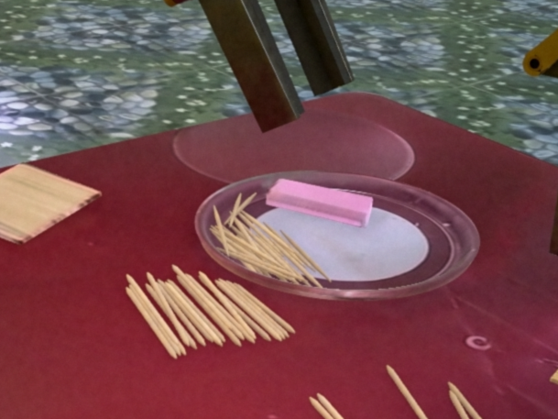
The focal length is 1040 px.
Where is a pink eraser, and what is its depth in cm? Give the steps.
Pixel: (285, 192)
Edge pixels: (268, 188), (370, 213)
Size in the image = sqrt((370 - 268)^2 + (213 - 188)^2) = 105 px
True size: about 6.0 cm
Distance from the camera = focal length * true size / size in the image = 1040 * 6.0 / 105 = 59.4 cm
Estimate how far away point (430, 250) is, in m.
0.540
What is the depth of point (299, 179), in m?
0.604
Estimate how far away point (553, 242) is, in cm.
43.2
